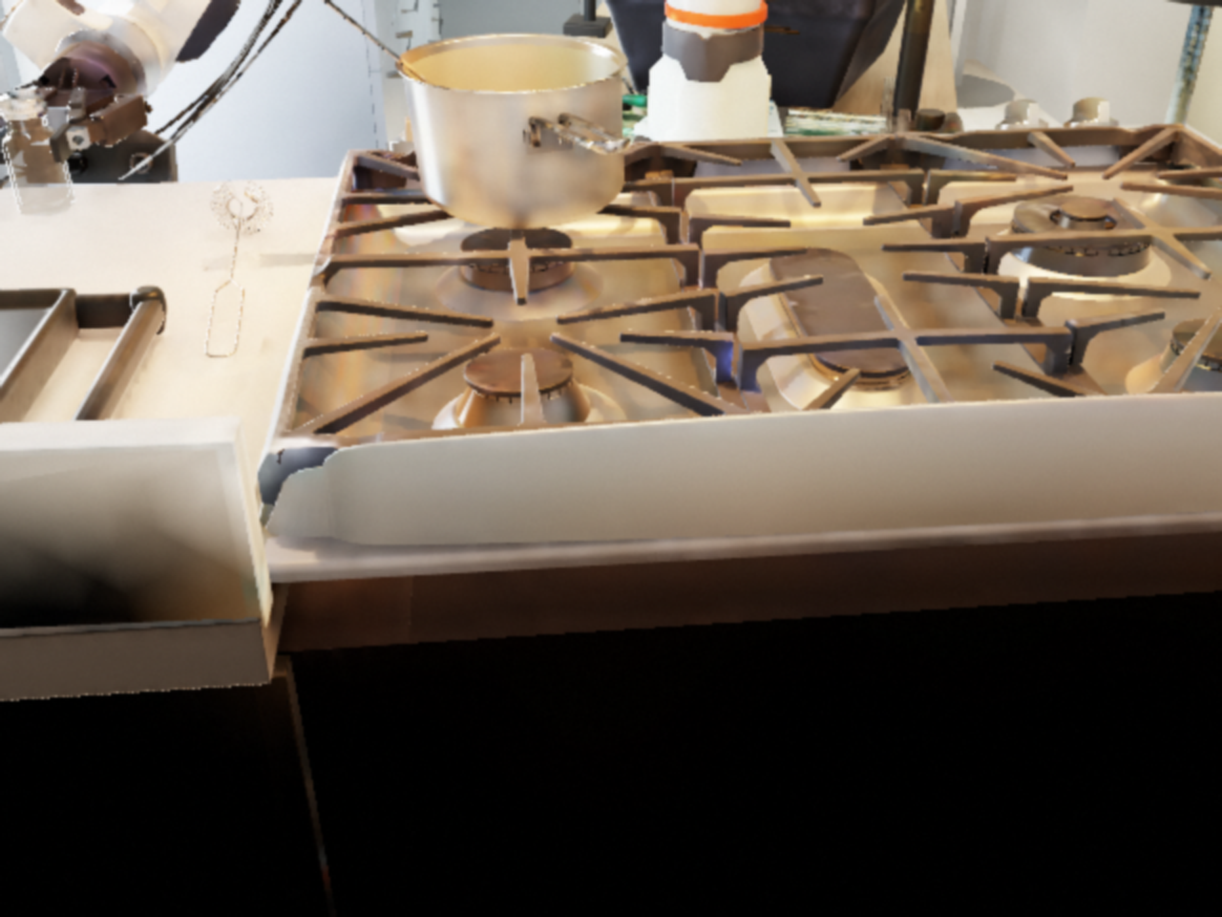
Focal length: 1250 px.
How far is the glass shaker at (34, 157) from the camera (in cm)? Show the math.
True size ~ 7.8 cm
Edge pixels: (25, 120), (49, 215)
Size in pixels = sqrt((49 - 25)**2 + (215 - 120)**2) = 98 px
Distance = focal length * true size / size in pixels = 1250 * 7.8 / 98 = 99.5 cm
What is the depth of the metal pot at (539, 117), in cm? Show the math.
True size ~ 15.5 cm
Edge pixels: (412, 135), (622, 125)
Size in pixels = sqrt((622 - 412)**2 + (135 - 125)**2) = 210 px
Distance = focal length * true size / size in pixels = 1250 * 15.5 / 210 = 92.3 cm
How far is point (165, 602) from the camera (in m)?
0.610
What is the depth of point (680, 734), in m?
0.711
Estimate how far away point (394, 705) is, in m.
0.679
